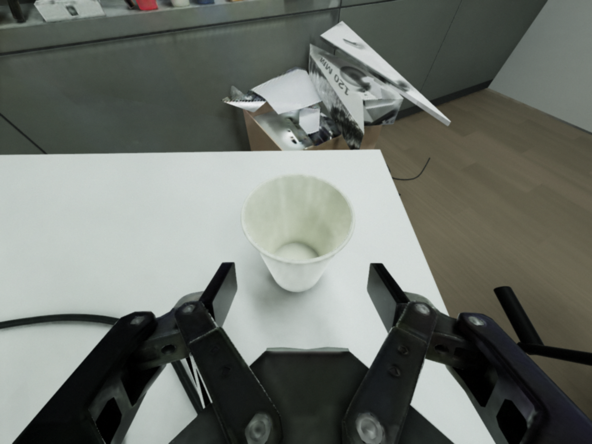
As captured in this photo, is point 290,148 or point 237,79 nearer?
point 290,148

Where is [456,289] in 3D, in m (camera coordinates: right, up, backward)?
(0.743, -0.312, -0.982)

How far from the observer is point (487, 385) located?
81 mm

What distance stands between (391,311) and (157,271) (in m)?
0.257

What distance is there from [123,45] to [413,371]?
112.6cm

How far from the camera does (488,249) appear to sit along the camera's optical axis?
1104mm

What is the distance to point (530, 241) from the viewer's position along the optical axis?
3.712ft

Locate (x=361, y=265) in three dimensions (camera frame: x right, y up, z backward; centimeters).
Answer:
(7.9, -5.2, -25.7)

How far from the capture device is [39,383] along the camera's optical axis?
0.622 feet

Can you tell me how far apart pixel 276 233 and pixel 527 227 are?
1621 millimetres

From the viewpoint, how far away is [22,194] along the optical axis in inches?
12.57

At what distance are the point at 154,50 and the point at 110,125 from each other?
1.142ft

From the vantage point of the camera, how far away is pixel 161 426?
0.571ft

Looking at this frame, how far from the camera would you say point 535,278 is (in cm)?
101.3

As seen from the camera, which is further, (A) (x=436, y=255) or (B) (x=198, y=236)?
(A) (x=436, y=255)

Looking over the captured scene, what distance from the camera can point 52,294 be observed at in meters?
0.235

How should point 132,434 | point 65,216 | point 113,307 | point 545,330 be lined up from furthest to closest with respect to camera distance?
point 545,330
point 65,216
point 113,307
point 132,434
